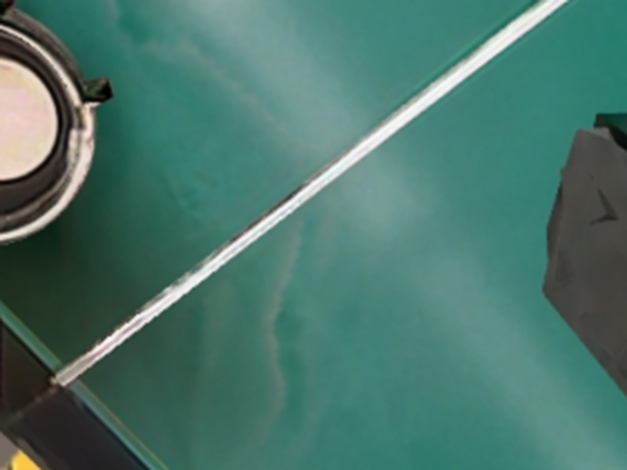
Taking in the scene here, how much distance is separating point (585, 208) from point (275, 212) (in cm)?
11.5

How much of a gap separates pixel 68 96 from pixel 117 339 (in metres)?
0.05

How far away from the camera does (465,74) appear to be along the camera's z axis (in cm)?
17.7

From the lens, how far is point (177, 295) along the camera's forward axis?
18.2 cm

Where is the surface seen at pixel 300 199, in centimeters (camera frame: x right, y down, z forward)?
(-0.3, -0.7, 18.0)

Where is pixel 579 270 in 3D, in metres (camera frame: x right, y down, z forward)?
(0.020, 0.003, 0.070)

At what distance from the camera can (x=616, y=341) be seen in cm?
6.5

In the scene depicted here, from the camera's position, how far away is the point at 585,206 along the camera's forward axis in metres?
0.07

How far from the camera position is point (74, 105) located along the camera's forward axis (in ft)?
0.51

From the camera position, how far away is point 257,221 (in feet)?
0.59

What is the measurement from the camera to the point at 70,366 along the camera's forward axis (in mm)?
183

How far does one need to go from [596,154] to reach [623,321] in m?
0.01

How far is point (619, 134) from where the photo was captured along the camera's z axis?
6.9cm
